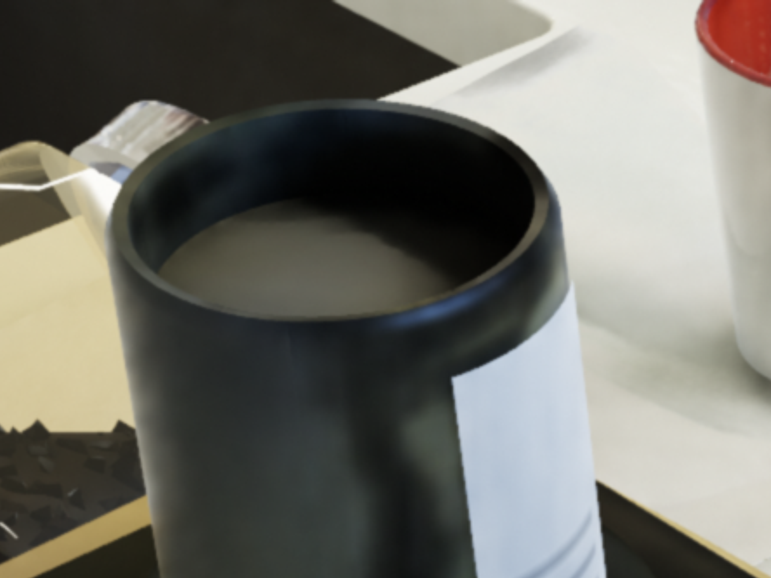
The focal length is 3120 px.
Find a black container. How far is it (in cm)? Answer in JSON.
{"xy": [304, 424], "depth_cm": 42.2}
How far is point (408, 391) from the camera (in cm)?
42.1
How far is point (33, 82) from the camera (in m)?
1.459
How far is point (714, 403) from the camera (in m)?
0.903
